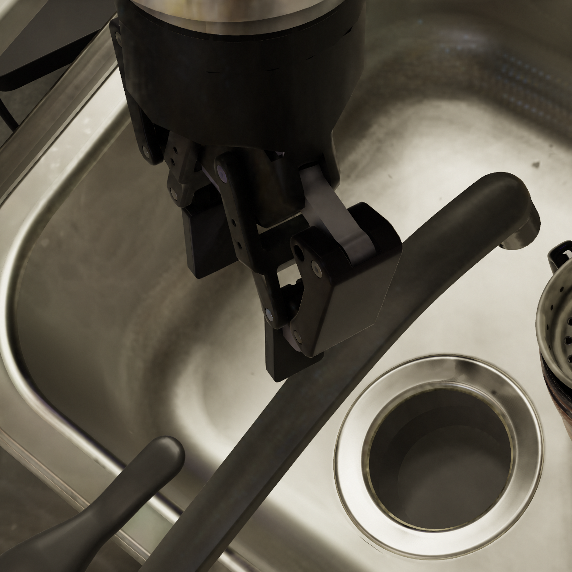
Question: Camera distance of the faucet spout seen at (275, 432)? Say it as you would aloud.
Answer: Six hundred eighteen millimetres.

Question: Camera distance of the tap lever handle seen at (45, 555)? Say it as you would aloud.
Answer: Six hundred six millimetres.

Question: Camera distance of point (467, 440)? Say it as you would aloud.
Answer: Eight hundred ninety-eight millimetres.

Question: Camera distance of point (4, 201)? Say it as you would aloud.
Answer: Eight hundred twenty-nine millimetres.

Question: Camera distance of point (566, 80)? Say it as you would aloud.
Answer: Eight hundred ninety-seven millimetres.

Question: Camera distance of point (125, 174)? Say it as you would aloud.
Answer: Eight hundred fifty millimetres.

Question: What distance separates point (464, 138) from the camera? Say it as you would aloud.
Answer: Nine hundred twenty-nine millimetres.

